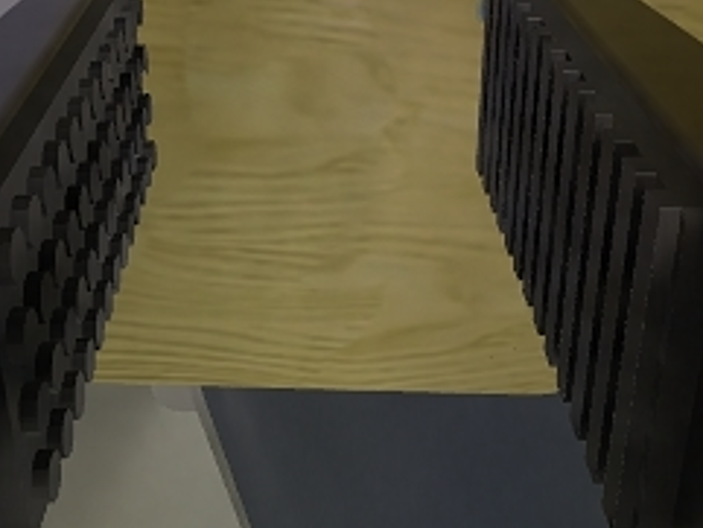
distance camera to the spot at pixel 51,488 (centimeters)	6.1
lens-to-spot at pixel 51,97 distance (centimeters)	6.7
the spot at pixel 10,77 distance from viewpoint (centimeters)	6.8
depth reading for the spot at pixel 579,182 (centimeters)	6.8
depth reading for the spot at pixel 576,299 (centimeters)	7.0
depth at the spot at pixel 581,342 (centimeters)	6.9
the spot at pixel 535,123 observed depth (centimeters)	8.1
